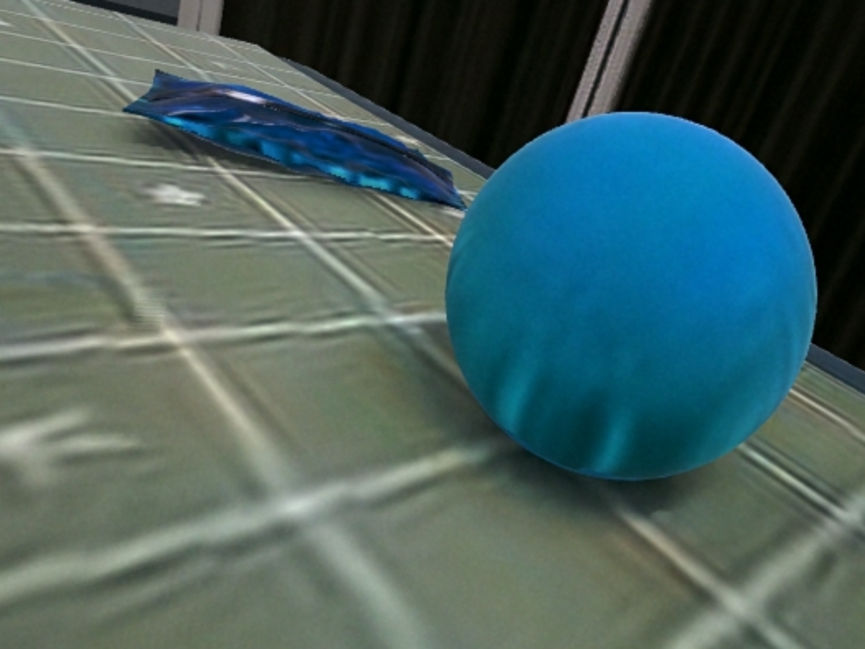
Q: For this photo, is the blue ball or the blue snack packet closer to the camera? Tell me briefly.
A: Should be the blue ball.
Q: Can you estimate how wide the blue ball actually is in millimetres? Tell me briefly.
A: About 59 mm, judging by the image.
